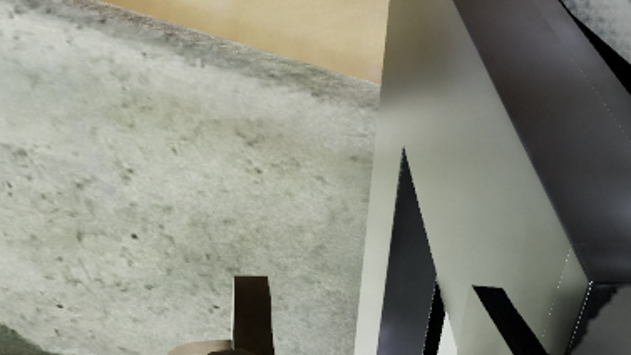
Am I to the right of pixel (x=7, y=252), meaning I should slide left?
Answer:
Yes.
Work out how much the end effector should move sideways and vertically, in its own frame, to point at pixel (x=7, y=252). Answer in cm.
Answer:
It's 17.6 cm to the left and 10.4 cm down.
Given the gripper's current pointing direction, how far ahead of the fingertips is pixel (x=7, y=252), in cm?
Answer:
Around 30.1 cm forward.
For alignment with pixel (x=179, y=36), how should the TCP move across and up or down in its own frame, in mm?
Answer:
To line the gripper up with pixel (x=179, y=36) in its own frame, it should move 60 mm to the left and 29 mm up.
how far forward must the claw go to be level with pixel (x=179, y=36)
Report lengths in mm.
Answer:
273 mm along the approach axis.
